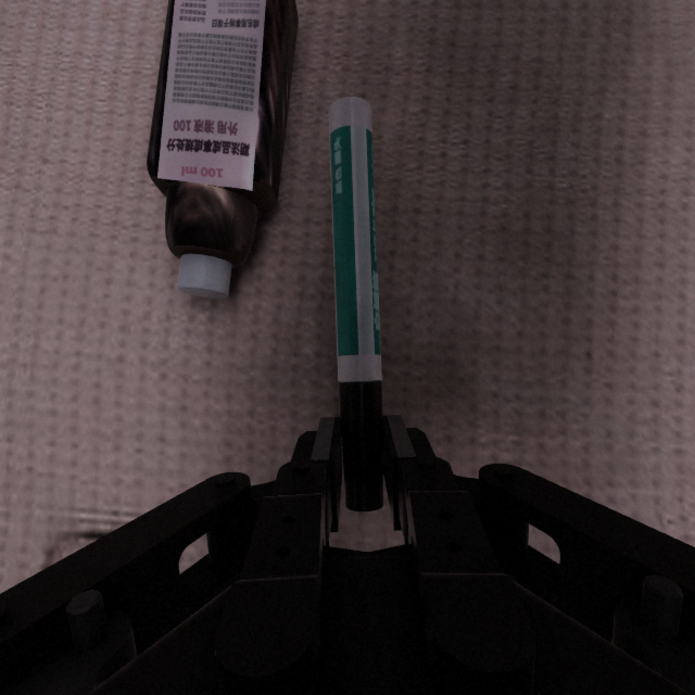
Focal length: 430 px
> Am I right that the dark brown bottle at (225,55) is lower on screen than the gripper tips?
no
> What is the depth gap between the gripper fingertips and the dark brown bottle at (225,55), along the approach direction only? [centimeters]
7.3 cm
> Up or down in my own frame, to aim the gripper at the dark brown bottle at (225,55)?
up
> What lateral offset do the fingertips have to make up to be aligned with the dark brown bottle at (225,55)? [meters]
0.060 m to the left
